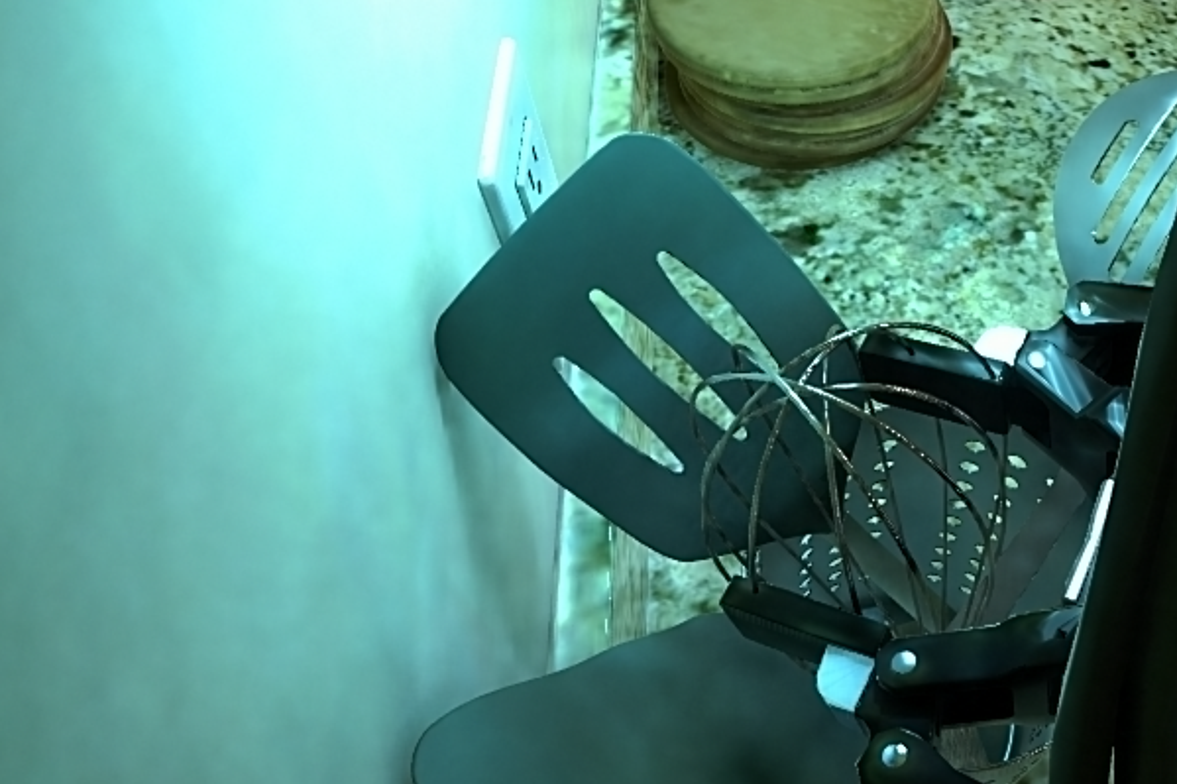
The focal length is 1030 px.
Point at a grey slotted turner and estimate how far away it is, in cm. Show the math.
Pixel: (560, 254)
Edges: (542, 471), (763, 226)
Apparent size = sqrt((763 - 542)^2 + (471 - 226)^2) = 330 px
True size ≈ 8.5 cm
Depth = focal length * true size / apparent size = 1030 * 8.5 / 330 = 26.5 cm
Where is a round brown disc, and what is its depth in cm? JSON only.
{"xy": [788, 146], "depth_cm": 60.8}
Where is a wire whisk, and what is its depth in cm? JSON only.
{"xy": [828, 348], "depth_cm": 20.7}
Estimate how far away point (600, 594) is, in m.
0.373
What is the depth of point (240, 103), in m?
0.162
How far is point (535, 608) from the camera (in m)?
0.346
